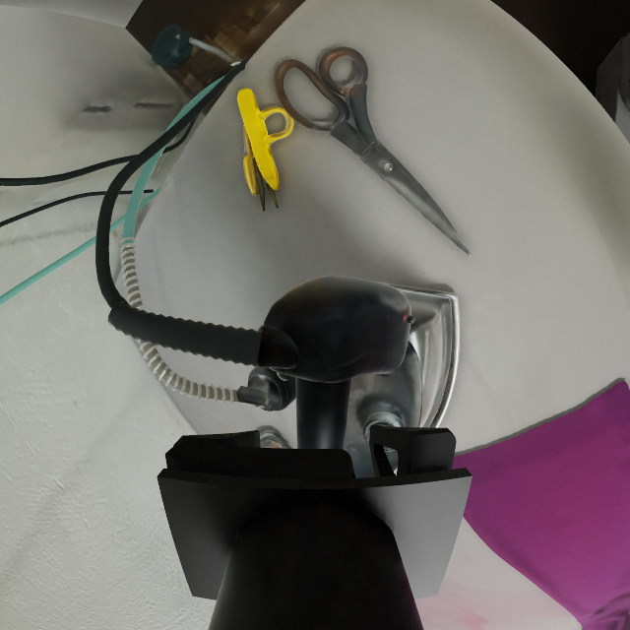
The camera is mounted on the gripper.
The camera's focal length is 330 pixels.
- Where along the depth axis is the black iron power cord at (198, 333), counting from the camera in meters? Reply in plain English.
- Around 0.131 meters.
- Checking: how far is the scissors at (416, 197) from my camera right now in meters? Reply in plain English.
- Roughly 0.221 meters from the viewpoint.
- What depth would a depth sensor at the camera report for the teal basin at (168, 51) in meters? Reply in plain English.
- It's roughly 1.081 meters from the lens.
